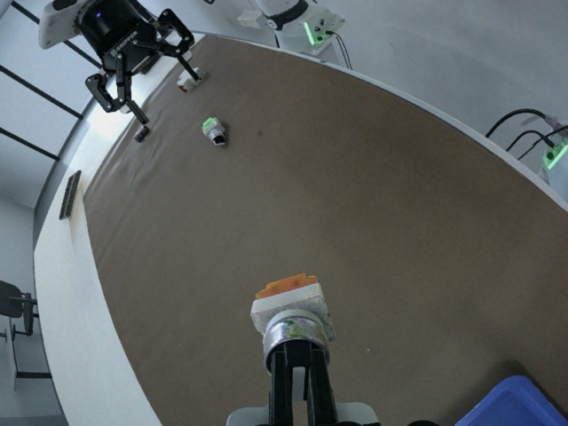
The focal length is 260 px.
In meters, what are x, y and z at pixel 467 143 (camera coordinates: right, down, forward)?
(0.279, -0.106, 0.312)

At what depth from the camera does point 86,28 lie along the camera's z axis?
18.4 centimetres

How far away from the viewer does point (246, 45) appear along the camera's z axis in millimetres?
620

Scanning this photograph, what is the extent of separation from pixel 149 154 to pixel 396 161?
626mm

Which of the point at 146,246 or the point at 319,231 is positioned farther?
the point at 146,246

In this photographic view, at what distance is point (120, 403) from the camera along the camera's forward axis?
450mm

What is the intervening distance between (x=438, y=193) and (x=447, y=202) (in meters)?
0.019

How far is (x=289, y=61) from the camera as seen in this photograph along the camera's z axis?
52.0 centimetres

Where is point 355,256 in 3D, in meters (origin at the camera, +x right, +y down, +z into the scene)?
(0.099, 0.061, 0.344)

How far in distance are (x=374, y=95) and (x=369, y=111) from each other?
3.8cm

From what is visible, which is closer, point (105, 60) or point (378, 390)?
point (105, 60)

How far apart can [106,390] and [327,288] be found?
2.308 feet

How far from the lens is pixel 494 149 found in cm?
28.8

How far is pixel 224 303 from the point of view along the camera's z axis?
0.408 m

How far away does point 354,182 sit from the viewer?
0.376m

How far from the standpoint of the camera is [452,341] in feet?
0.810

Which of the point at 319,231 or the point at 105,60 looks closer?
the point at 105,60
